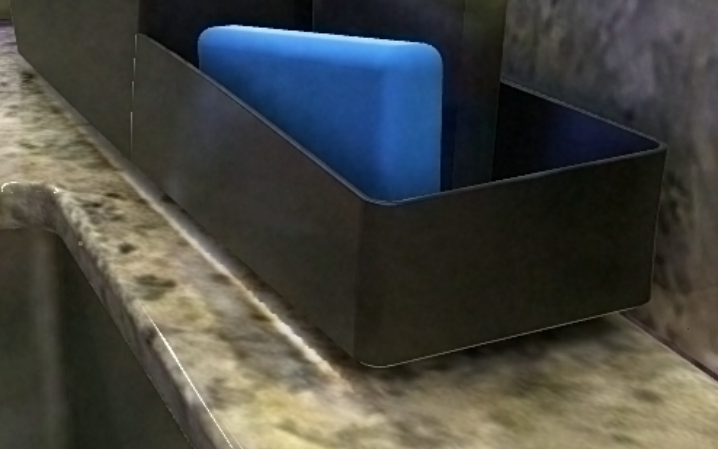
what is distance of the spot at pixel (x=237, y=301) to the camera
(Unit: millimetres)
About 286 mm.
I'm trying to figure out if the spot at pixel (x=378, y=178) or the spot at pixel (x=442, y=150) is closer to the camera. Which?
The spot at pixel (x=378, y=178).
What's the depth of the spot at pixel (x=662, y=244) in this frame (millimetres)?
About 281 mm.
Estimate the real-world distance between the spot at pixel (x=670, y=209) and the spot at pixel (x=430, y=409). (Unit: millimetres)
About 84 mm.
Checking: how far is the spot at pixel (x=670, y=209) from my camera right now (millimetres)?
About 276 mm.
